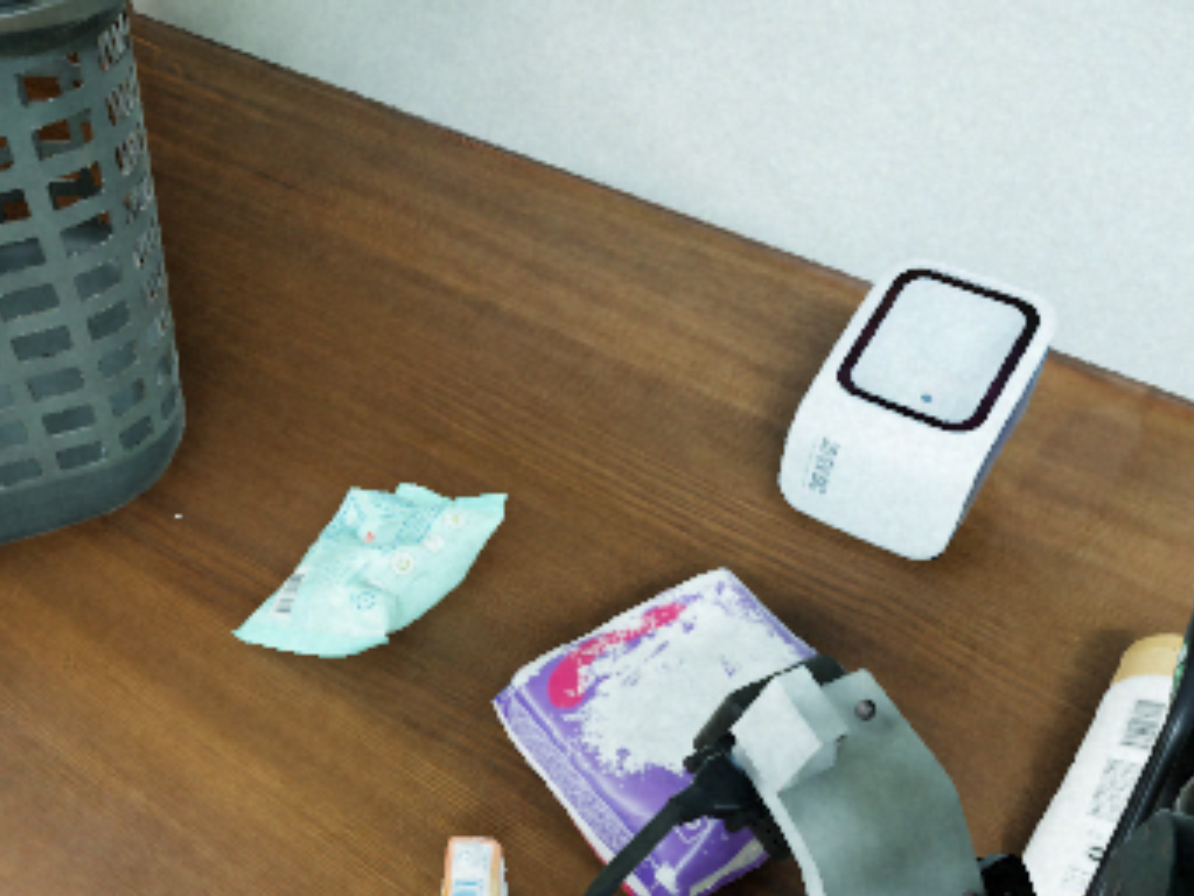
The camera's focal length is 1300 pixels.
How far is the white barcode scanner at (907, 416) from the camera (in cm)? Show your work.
Actual size ≈ 13.6 cm
Edges: (850, 531), (978, 276)
Size in the image = sqrt((978 - 850)^2 + (531 - 276)^2) = 285 px
Distance from the camera = focal length * actual size / size in the image = 1300 * 13.6 / 285 = 62.0 cm
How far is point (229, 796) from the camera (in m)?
0.556
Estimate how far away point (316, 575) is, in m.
0.597
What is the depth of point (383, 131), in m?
0.921
